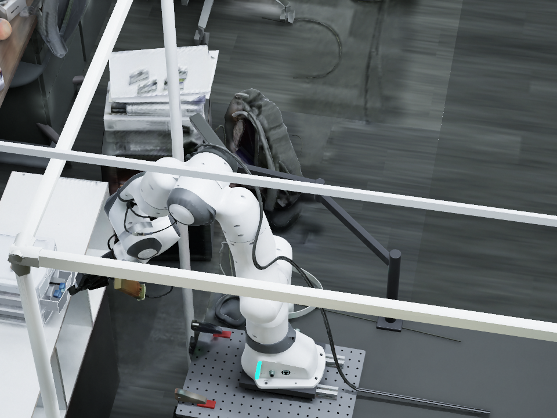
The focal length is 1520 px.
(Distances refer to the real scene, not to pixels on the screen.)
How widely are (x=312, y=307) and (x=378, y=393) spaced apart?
13.46 inches

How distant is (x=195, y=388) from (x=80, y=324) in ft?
1.990

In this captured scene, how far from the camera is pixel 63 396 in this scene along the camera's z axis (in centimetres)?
426.7

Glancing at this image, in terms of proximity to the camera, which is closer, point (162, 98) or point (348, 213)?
point (162, 98)

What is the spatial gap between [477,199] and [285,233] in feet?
2.380

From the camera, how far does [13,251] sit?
2.927m

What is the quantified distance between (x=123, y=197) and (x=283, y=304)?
493mm

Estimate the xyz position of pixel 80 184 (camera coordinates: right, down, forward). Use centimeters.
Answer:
(-58.7, -7.3, 449.6)

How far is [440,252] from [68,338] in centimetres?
153.2

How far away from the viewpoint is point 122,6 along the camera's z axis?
3417 mm

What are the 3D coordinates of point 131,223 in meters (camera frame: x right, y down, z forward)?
(-0.380, 0.037, 3.939)

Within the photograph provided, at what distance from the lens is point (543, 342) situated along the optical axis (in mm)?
4162

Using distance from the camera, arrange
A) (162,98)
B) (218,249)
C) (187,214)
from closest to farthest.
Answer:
(187,214) < (162,98) < (218,249)

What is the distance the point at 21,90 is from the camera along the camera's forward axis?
5.568 metres

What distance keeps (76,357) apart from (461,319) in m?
1.893

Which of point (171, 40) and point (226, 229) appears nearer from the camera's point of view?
point (226, 229)

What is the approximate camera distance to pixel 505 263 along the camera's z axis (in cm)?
537.9

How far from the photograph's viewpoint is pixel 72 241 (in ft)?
14.258

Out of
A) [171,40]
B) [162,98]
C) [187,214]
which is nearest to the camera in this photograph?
[187,214]

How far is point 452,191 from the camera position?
561.4 centimetres

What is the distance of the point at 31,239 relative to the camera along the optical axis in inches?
116.44

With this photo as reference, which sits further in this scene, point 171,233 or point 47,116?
point 47,116

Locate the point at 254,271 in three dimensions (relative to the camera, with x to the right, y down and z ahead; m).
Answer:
(-0.059, 0.152, 3.707)
